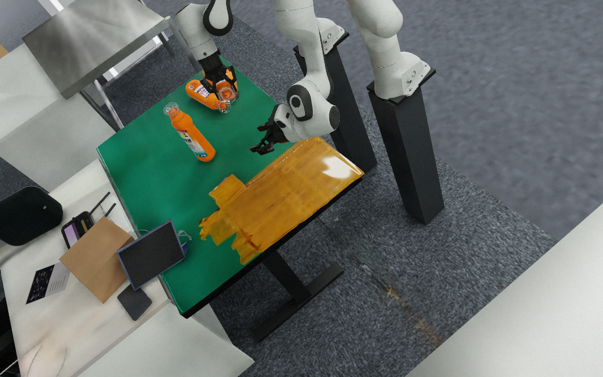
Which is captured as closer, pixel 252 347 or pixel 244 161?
pixel 244 161

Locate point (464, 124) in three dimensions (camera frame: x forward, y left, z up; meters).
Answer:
(2.656, -0.934, 0.365)

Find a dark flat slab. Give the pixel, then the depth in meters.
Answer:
[127,298], 1.725 meters

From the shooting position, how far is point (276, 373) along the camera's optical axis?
217.9 centimetres

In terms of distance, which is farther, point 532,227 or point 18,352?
point 532,227

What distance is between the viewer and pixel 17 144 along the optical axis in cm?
288.8

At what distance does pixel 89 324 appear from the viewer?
1.727 m

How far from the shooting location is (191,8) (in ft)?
5.218

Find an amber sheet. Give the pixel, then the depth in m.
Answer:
(301, 188), 1.733 m

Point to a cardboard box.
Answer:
(99, 260)

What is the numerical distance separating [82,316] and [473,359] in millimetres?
1390

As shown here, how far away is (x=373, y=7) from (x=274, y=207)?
29.92 inches

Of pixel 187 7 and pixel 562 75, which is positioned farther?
pixel 562 75

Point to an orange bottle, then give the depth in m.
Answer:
(195, 141), 1.903 m

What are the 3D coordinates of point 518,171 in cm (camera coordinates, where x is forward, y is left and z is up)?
(236.3, -110.3, 8.5)

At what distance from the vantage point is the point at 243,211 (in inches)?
69.51

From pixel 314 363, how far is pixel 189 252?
0.845 metres

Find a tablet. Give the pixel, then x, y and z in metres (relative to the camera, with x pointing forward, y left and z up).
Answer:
(133, 259), at (1.685, 0.607, -0.257)

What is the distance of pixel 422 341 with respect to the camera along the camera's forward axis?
6.685ft

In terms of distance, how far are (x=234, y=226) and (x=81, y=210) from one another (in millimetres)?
865

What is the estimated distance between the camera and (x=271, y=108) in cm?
207.1

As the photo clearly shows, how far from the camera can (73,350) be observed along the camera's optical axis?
1.679 metres

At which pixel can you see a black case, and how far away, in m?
(35,207), 1.999 m
